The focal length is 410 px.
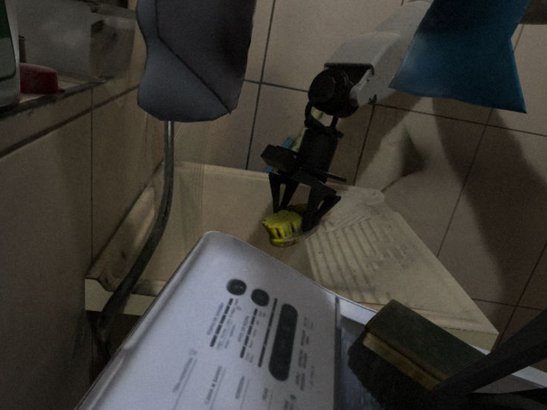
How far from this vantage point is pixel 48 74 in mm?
377

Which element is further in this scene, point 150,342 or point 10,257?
point 10,257

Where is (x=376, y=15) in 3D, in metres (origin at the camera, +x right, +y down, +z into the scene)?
(0.256, -0.469, 1.002)

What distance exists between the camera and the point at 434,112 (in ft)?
3.578

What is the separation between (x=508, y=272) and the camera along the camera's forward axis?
1.275 meters

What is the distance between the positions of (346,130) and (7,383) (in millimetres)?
941

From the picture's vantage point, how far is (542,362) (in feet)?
4.614

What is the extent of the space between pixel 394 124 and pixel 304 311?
81.2cm

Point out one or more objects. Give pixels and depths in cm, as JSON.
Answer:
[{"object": "scrub sponge", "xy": [397, 328], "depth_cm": 41.7}, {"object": "blue hanging cloth", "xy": [469, 35], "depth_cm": 25.9}, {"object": "grey hanging cloth", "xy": [187, 45], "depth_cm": 27.9}, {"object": "red cap", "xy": [46, 81], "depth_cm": 37.6}, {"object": "grey hose", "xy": [146, 254], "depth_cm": 56.4}, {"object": "yellow bristle brush", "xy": [291, 222], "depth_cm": 63.3}]

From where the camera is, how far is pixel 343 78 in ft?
1.955

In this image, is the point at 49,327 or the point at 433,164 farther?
the point at 433,164

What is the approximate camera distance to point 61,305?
460 millimetres

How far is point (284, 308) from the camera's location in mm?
412

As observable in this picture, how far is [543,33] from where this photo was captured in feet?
3.331

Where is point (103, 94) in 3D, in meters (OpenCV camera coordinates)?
(-0.215, -0.139, 0.512)

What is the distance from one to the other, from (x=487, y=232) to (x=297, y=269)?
635mm

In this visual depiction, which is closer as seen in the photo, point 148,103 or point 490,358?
point 490,358

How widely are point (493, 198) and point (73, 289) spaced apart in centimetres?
112.6
